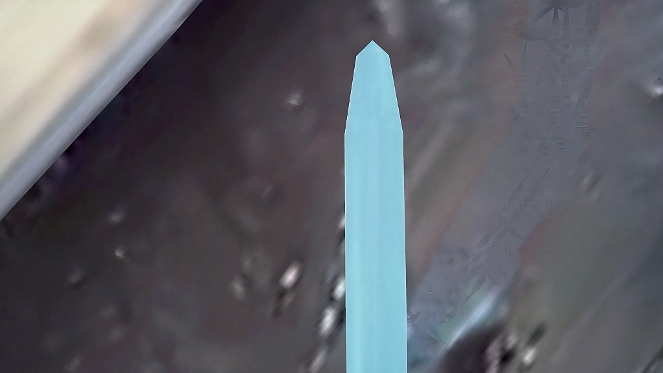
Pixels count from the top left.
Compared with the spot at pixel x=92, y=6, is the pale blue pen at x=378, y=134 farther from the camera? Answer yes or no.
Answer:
no
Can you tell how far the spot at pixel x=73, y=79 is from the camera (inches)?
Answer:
7.2 in
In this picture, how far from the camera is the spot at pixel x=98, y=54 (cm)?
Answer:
18.6 cm
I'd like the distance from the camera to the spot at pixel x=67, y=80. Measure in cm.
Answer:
18.3 cm
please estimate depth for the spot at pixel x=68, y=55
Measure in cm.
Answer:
18.4 cm
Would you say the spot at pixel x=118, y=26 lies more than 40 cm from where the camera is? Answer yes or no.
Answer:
no
